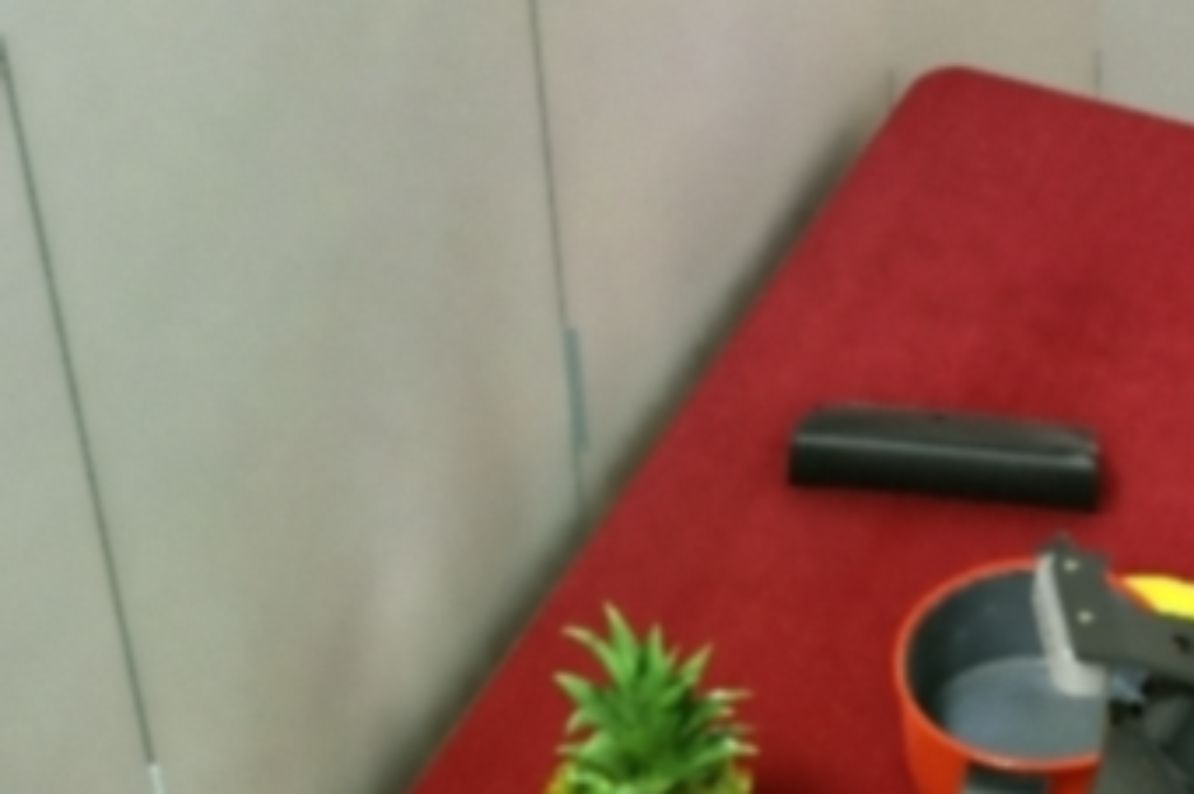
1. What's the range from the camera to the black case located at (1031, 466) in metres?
That's 2.00 m.
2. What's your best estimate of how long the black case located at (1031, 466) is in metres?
Around 0.17 m long.
